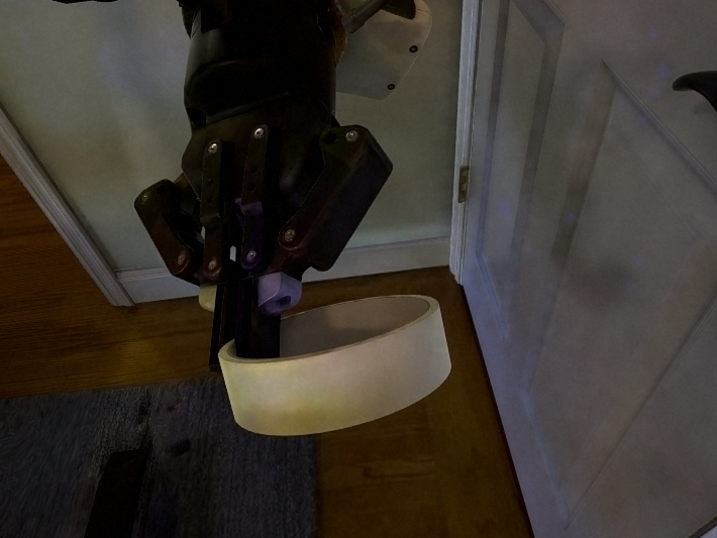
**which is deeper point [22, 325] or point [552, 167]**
The more distant is point [22, 325].

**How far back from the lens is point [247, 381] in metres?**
It's roughly 0.162 m from the lens.

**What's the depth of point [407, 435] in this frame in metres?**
The depth is 1.111 m.

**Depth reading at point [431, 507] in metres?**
Depth: 1.002 m.

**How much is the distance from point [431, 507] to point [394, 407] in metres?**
About 0.962 m apart.

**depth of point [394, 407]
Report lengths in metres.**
Estimated at 0.158 m.

